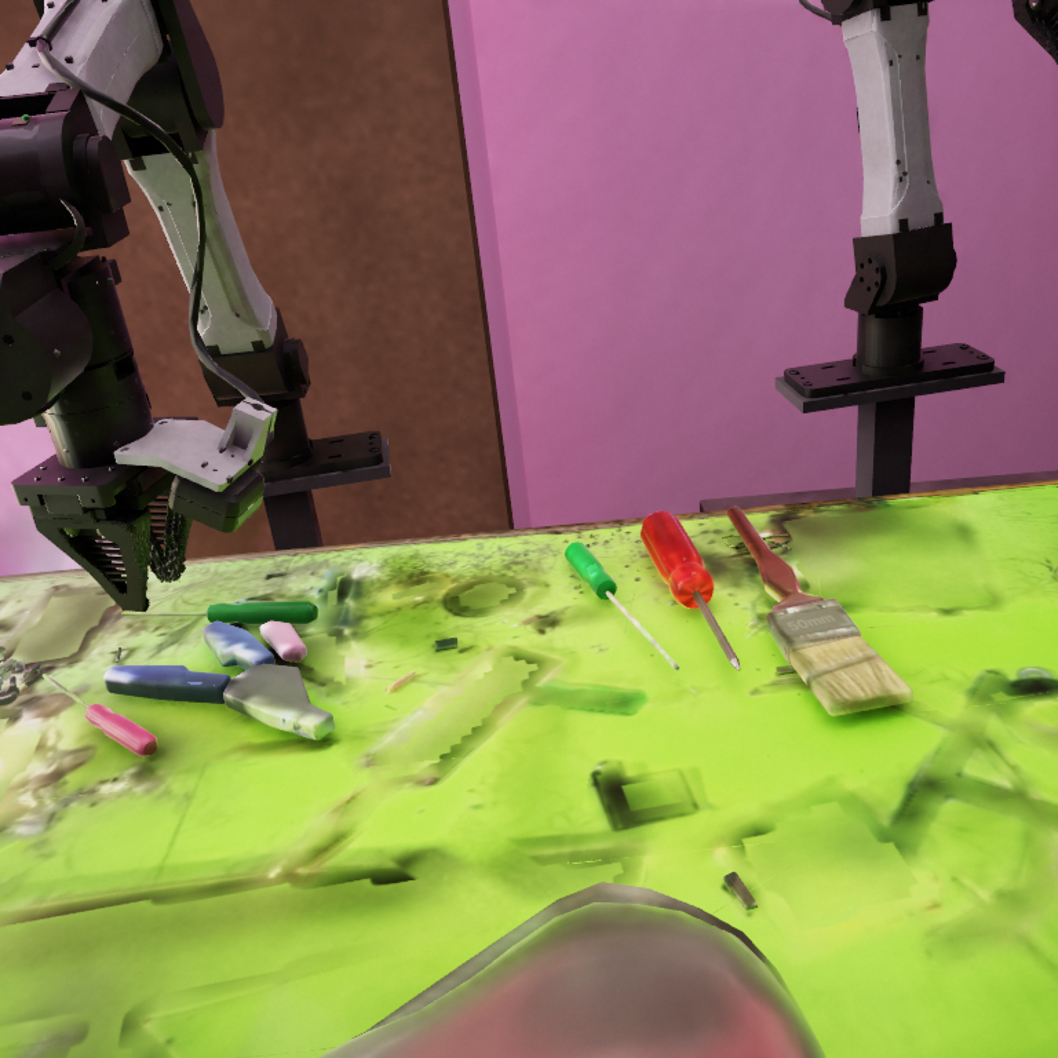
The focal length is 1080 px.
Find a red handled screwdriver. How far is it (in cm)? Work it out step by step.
Pixel: (668, 553)
Edge pixels: (677, 602), (713, 581)
Size in the image = √((713 − 677)² + (602 − 581)²) = 42 px
Actual size ≈ 2.8 cm
Depth = focal length × actual size / size in the image = 1080 × 2.8 / 42 = 72.0 cm
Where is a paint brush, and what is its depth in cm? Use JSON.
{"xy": [823, 623], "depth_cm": 69.2}
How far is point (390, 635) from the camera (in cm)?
76.1
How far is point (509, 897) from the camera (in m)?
0.528
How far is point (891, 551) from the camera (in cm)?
79.2
